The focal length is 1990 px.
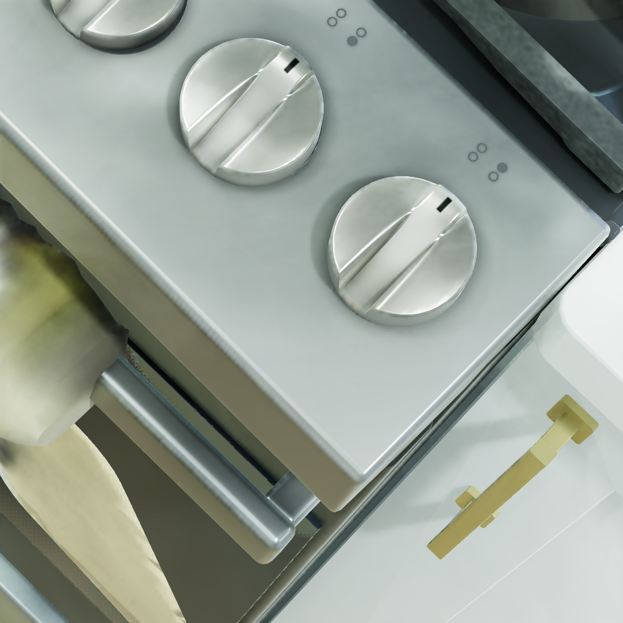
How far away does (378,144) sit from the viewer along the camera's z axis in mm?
742

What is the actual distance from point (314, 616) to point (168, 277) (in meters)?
0.513

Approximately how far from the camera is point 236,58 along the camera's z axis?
2.386ft

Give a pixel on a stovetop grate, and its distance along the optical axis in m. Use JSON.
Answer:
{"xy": [486, 24], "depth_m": 0.744}

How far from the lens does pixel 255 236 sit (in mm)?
733

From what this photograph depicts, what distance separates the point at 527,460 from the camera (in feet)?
2.675

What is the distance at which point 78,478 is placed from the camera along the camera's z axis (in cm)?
94.9

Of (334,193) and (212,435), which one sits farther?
(212,435)

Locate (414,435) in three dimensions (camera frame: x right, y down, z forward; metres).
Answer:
(0.040, 0.048, 0.767)

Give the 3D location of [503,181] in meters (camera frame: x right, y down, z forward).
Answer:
(0.071, -0.048, 0.742)

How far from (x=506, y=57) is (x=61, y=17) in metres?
0.166

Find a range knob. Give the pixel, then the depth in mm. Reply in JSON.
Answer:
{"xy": [248, 85], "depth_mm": 727}

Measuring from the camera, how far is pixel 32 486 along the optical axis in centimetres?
100.9

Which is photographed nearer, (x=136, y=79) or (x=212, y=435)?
(x=136, y=79)

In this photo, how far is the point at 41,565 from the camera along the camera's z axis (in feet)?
4.251

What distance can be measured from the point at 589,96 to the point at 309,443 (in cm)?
16.6

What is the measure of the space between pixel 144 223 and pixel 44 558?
59.1 centimetres

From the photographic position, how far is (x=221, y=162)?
732 mm

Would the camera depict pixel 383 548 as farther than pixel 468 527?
Yes
